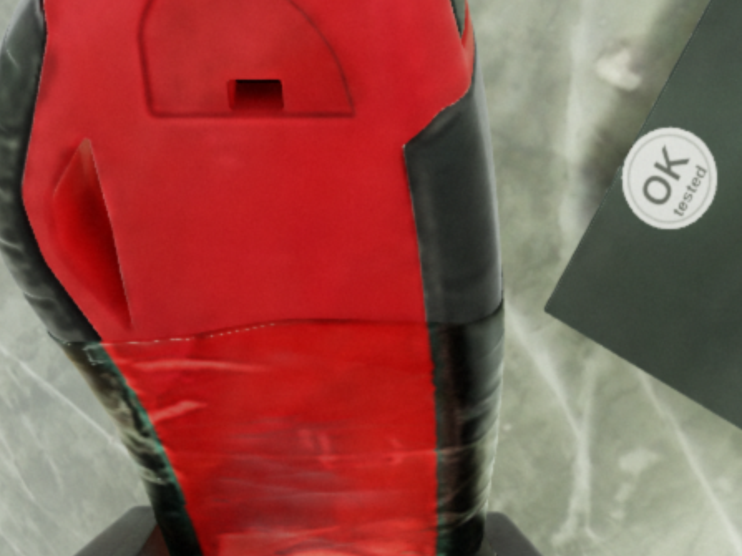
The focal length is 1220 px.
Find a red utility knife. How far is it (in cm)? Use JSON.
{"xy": [321, 468], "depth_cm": 11.2}
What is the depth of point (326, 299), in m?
0.10
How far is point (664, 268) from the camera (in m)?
0.21
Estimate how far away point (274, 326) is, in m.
0.10
